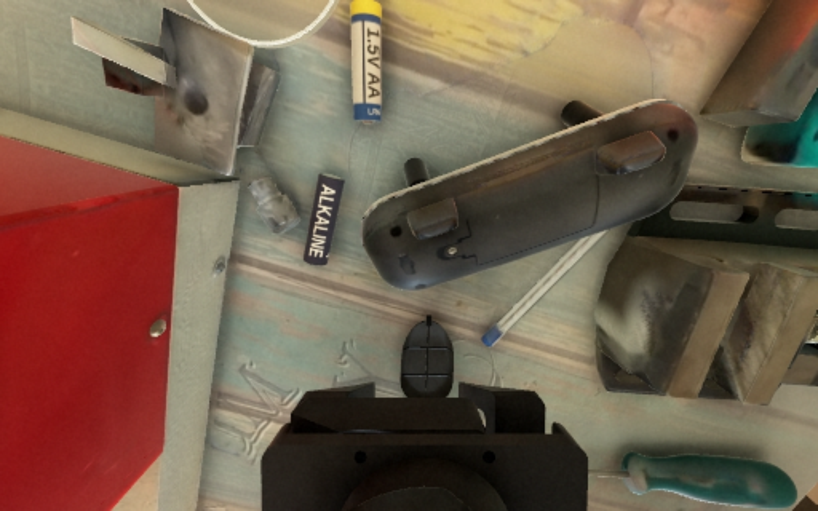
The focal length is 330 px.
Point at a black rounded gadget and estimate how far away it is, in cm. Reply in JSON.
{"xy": [574, 181], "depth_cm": 13.4}
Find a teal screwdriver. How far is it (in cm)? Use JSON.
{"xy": [726, 479], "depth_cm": 21.2}
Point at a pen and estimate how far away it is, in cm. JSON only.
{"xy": [574, 256], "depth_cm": 18.3}
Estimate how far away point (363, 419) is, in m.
0.119
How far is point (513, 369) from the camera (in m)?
0.216
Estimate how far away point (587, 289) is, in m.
0.198
